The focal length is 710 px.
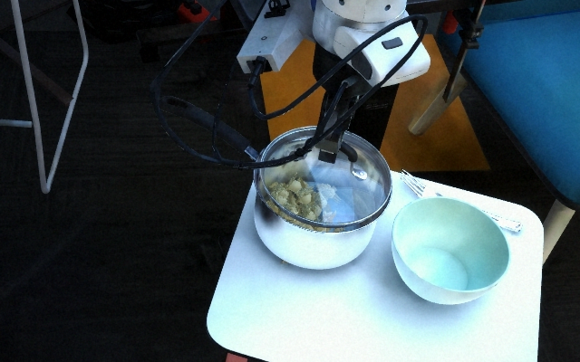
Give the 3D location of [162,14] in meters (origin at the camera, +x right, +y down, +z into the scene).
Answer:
(-0.388, -0.509, 2.176)

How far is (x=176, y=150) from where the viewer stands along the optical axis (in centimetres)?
189.1

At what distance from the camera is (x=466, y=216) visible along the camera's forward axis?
0.94 meters

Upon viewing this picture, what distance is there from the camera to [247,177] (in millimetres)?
1857

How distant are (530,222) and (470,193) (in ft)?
0.31

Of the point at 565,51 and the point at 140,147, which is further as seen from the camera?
the point at 140,147

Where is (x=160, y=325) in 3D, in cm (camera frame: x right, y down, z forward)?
(-27.9, 31.2, 154.5)

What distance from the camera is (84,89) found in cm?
200.5

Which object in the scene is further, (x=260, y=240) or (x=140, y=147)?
(x=140, y=147)

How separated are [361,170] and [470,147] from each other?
1.23 m

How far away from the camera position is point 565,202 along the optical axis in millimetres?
1448

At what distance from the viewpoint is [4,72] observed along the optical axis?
79.11 inches

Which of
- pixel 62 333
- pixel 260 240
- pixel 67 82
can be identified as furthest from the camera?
pixel 67 82

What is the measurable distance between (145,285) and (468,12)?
2.969 feet

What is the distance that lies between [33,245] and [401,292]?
1.03 meters

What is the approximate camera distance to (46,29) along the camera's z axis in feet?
7.08

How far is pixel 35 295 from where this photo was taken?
155.6 centimetres
